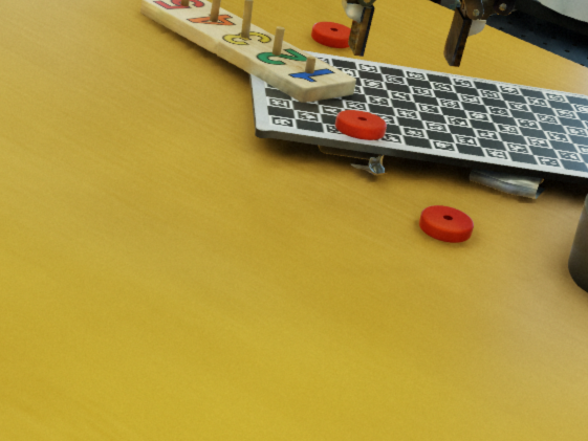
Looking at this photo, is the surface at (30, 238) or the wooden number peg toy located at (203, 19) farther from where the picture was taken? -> wooden number peg toy located at (203, 19)
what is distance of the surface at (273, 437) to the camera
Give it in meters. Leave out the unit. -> 0.851
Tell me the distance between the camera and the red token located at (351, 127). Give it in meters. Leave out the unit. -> 1.146
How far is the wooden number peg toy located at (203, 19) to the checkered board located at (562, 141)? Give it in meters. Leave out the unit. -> 0.309
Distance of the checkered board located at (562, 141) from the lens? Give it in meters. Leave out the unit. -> 1.227
